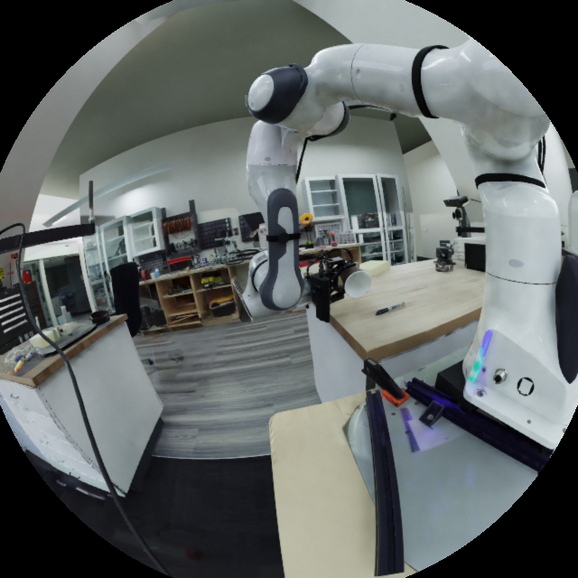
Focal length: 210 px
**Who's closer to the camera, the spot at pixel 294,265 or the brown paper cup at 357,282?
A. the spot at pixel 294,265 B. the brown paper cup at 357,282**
A.

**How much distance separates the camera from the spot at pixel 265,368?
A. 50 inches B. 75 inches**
B.

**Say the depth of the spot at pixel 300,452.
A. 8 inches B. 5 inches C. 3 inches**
A.

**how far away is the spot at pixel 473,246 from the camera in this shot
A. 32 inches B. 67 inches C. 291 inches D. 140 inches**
A.

